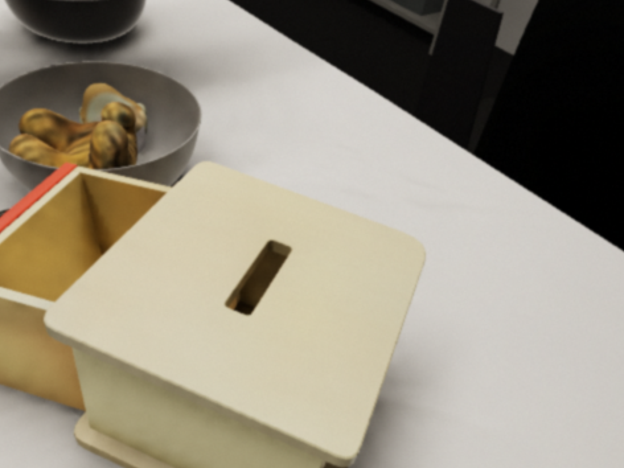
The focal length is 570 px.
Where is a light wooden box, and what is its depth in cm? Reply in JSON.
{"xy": [209, 275], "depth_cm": 29.2}
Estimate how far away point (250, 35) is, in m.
0.778
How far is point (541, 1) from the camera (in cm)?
85.0
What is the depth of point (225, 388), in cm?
24.6
